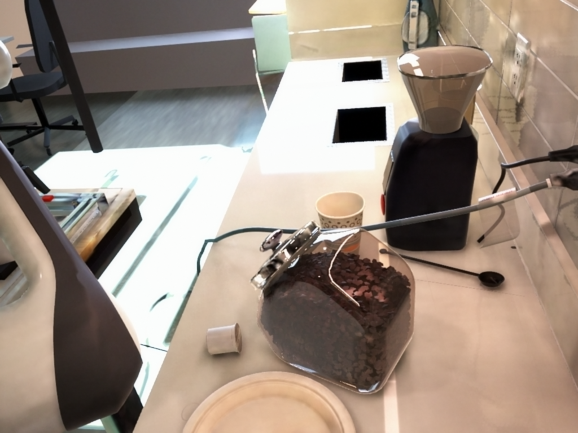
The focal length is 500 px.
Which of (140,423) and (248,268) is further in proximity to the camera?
(248,268)

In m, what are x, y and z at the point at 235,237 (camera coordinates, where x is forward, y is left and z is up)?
(1.030, 0.110, -0.043)

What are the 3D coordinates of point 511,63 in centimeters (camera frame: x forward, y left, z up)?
(97.8, -43.6, 30.0)

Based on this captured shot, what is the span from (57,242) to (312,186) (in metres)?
0.852

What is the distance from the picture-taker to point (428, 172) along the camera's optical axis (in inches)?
32.53

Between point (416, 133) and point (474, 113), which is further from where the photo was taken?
point (474, 113)

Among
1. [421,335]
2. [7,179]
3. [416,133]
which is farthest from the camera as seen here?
[416,133]

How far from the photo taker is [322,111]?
1568 mm

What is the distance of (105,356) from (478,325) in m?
0.604

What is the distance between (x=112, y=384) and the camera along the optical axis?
1.058 feet

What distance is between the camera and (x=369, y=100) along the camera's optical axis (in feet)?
5.258

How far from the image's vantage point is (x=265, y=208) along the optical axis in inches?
43.74

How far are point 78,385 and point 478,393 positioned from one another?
534mm

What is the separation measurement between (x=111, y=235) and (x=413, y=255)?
2.195ft

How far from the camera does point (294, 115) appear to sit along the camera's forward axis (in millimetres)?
1566

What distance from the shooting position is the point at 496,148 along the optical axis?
1.033m

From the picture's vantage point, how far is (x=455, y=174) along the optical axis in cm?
82.3
